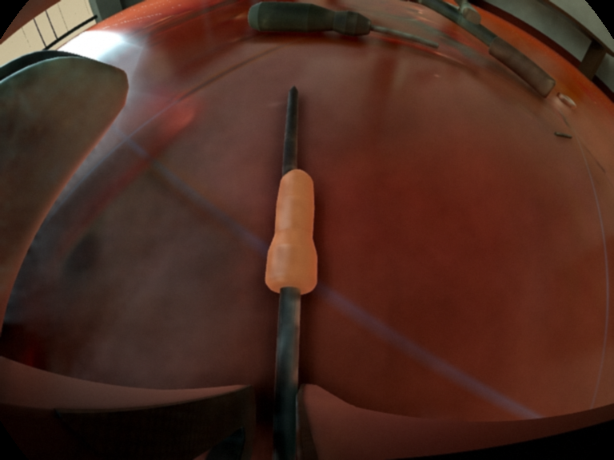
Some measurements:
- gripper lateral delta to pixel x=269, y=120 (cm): left by 1.1
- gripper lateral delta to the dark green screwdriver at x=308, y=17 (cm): right by 1.0
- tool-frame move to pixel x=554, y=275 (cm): right by 12.8, up by 2.9, forward by 1.5
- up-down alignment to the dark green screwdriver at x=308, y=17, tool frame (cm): up by 26.5
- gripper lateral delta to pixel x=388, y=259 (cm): right by 3.7
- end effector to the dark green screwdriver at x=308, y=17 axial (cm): 7.9
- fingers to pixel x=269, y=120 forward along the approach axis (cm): 4.5
